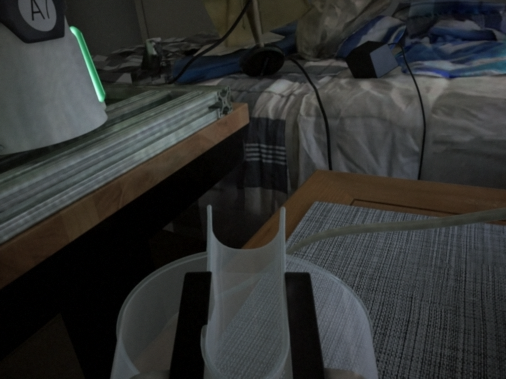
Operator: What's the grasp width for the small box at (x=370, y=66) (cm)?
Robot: 10
